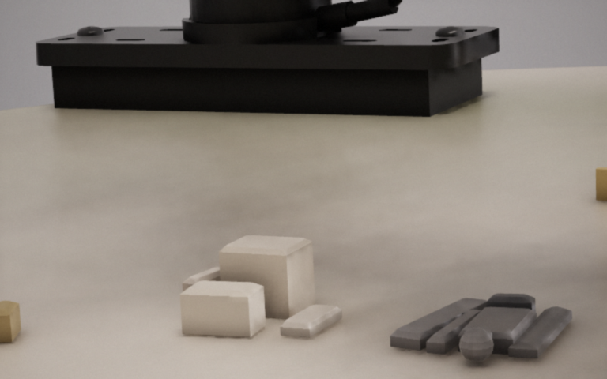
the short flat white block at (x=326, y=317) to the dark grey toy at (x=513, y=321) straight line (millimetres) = 47
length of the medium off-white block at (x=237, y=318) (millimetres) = 20
